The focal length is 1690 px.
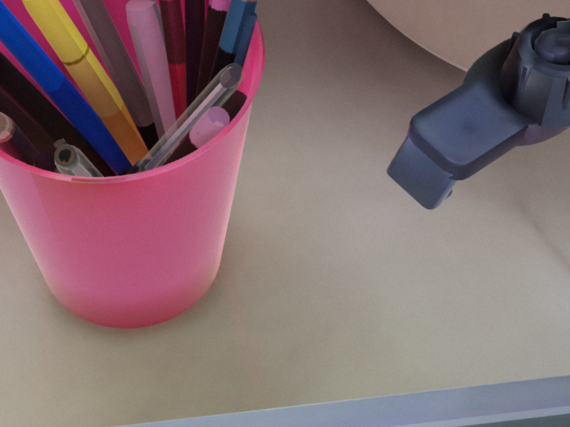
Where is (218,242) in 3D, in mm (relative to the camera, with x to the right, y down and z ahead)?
(-27, 12, 688)

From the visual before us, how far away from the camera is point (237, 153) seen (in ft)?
2.092

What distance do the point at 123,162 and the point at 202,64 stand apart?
86 millimetres

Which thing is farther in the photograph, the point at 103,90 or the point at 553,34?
the point at 103,90

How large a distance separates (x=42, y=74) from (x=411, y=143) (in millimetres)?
239

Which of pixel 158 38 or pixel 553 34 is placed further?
pixel 158 38

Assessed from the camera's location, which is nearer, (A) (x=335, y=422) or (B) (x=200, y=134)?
(A) (x=335, y=422)

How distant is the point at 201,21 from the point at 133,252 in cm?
9.3

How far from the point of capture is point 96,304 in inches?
27.11

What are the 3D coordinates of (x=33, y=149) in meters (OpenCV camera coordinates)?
(-0.094, -0.024, 0.631)

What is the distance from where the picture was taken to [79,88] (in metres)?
0.684

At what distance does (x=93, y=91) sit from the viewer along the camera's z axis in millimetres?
683

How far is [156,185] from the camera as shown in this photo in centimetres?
60.2

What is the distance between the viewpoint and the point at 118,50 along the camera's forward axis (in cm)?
67.5

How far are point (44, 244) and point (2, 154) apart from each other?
0.228 ft

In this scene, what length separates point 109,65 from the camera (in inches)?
26.71

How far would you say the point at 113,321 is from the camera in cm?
70.2
